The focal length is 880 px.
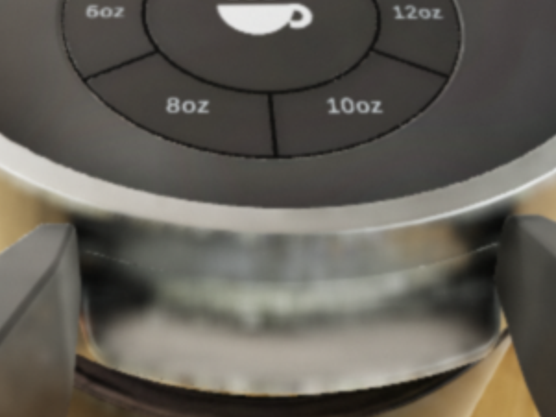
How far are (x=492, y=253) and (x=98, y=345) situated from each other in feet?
0.17

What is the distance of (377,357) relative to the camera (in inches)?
4.26

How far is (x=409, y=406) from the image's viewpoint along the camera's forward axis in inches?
5.71

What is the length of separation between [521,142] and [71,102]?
0.07 m

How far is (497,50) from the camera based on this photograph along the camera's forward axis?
0.477ft

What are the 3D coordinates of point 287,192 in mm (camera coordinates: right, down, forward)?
(1, -2, 123)

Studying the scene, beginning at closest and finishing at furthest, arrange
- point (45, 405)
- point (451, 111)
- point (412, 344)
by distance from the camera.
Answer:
1. point (45, 405)
2. point (412, 344)
3. point (451, 111)

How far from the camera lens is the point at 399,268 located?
0.357ft

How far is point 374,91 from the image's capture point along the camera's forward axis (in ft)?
0.45

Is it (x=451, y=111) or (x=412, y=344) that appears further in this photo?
(x=451, y=111)

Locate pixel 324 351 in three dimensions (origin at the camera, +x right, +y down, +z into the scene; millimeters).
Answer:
(6, 17, 108)

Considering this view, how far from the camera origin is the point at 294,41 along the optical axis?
144 mm

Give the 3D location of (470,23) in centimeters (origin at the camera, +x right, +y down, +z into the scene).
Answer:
(3.2, -3.1, 14.9)

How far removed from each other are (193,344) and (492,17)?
8.0 cm

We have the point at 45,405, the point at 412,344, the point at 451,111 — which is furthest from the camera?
the point at 451,111

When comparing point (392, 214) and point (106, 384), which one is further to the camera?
point (106, 384)

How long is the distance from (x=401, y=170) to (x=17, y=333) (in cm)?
6.6

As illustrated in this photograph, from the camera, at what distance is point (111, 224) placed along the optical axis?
0.10 metres

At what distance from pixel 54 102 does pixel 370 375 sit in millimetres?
62

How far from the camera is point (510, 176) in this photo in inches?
4.33

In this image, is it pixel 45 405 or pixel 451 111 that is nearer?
pixel 45 405

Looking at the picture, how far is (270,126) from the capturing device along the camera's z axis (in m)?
0.13

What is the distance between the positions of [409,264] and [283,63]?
0.151 ft
